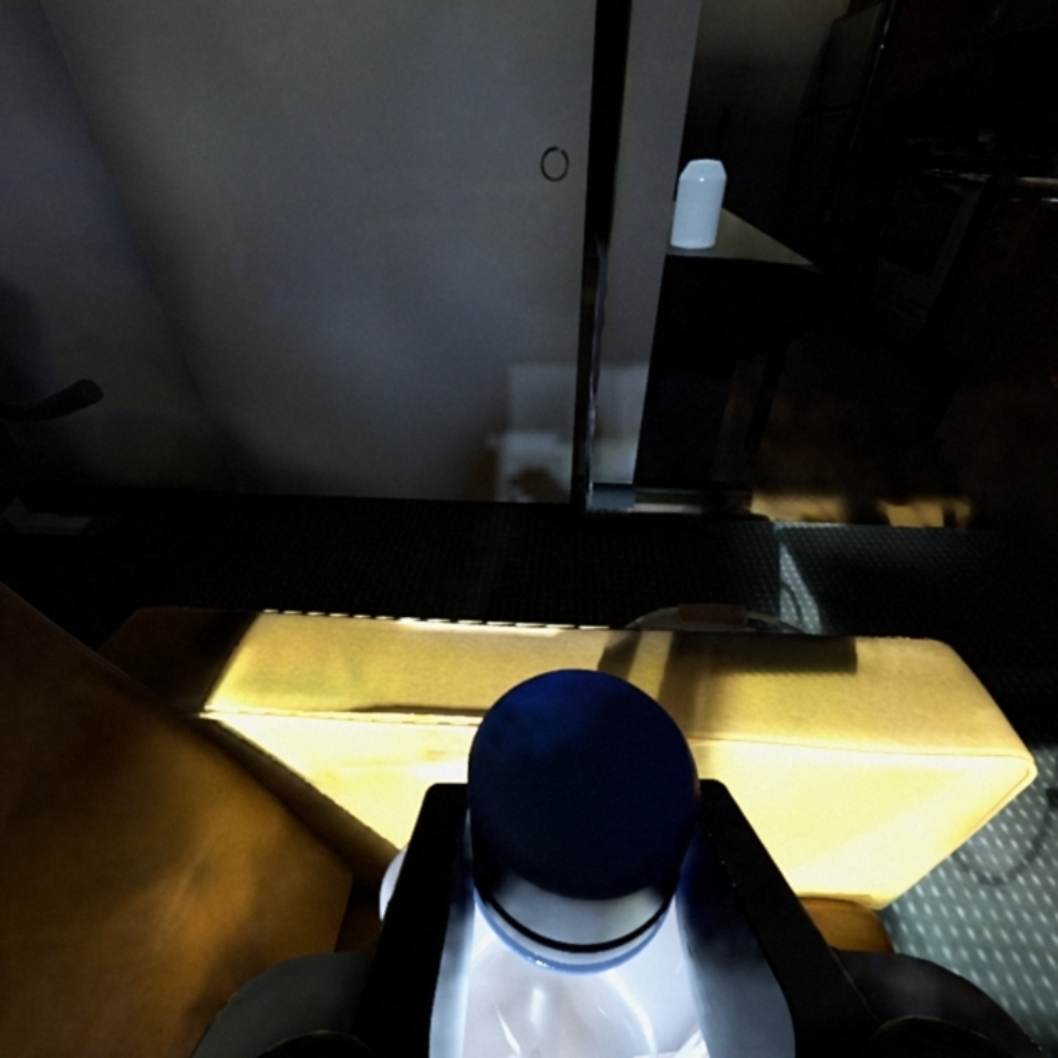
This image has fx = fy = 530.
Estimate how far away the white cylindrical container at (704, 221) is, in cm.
143.7
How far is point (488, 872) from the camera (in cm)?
6.6
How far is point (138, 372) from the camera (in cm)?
159.5
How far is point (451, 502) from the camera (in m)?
1.789
